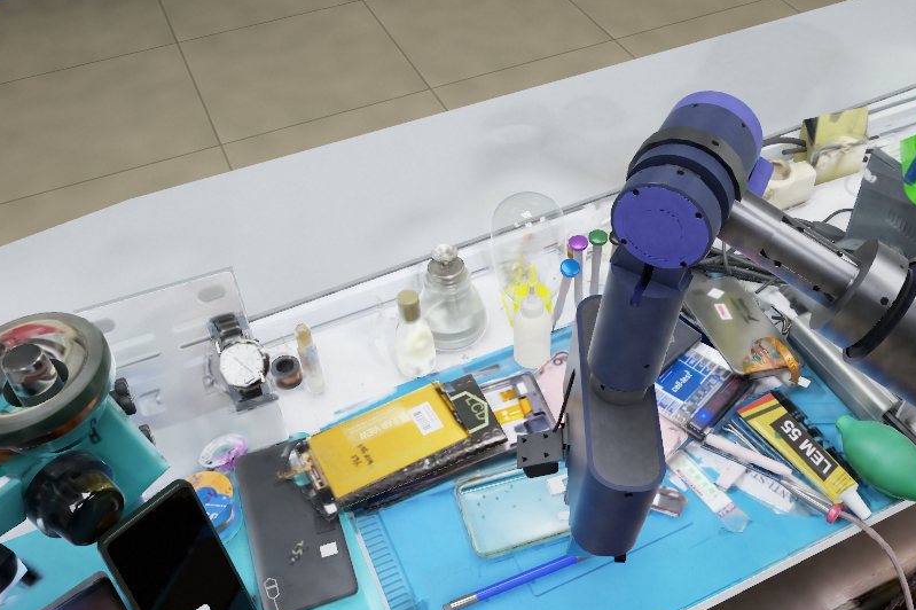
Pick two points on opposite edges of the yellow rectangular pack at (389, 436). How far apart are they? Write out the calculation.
True span ≈ 15.3 cm
Edges: (301, 489), (451, 401)
Span in the image = √((451 - 301)² + (489 - 401)²) = 174 px
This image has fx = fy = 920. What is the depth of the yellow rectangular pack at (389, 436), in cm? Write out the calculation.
Distance from the camera = focal length · true span / span in the image = 920 · 15.3 / 174 = 80.9 cm
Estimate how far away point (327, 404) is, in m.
0.884
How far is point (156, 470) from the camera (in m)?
0.640
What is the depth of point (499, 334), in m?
0.944
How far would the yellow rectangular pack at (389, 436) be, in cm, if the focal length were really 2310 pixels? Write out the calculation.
Distance from the camera = focal length · true span / span in the image = 2310 · 15.3 / 174 = 203.1 cm
